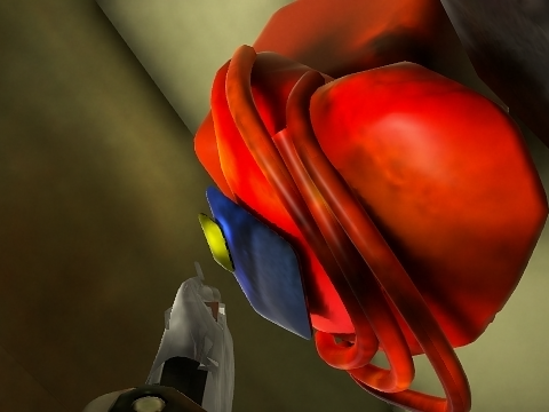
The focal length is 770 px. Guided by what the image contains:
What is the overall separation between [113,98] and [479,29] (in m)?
0.16

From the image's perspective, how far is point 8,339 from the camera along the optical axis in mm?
231

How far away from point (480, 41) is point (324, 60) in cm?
4.4

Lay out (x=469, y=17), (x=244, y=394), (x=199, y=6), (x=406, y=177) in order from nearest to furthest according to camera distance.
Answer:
(x=406, y=177) → (x=469, y=17) → (x=199, y=6) → (x=244, y=394)

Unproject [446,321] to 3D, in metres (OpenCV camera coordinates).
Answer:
(0.040, 0.026, 0.178)

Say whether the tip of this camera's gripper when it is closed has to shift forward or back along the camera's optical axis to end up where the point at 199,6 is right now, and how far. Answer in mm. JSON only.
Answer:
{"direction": "forward", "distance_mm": 119}

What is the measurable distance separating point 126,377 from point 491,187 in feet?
0.54

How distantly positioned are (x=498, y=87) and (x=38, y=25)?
0.17m

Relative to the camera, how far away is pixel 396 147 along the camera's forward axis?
0.14m

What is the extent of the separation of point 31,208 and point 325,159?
0.13m

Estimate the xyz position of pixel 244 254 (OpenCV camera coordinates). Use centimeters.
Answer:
(-0.8, 1.3, 20.1)

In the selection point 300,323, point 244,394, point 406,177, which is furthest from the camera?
point 244,394

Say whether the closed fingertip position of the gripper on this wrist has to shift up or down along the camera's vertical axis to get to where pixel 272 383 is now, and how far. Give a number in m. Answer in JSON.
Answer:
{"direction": "down", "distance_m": 0.054}

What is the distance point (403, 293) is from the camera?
0.16 metres

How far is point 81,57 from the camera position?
28.6 centimetres

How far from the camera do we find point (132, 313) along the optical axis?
0.28 m

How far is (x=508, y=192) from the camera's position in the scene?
0.467ft

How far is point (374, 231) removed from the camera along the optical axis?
0.15m

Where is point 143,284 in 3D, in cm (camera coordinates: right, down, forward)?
(-4.8, 2.9, 28.3)

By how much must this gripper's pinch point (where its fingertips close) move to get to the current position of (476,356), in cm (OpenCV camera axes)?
(6.3, 4.9, 19.7)

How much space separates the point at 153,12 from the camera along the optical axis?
29.5 centimetres

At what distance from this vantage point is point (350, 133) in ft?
0.49

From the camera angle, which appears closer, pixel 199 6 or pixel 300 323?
pixel 300 323

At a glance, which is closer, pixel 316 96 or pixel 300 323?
pixel 316 96

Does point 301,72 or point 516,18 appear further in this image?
point 301,72

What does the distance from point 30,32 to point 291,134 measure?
5.84 inches

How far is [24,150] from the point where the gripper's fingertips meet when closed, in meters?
0.15
